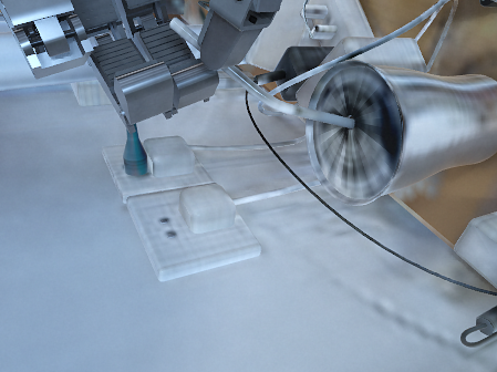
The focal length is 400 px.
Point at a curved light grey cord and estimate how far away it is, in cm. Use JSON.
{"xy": [386, 38], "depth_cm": 22.5}
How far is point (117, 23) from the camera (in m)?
0.219
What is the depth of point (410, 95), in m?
0.211
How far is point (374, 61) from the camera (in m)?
0.269
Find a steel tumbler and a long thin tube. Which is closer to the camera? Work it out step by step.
Steel tumbler: at (478, 111), depth ≈ 24.8 cm
Long thin tube: at (265, 95), depth ≈ 21.0 cm
Comparison: 21.0 < 24.8
Closer to the camera: long thin tube
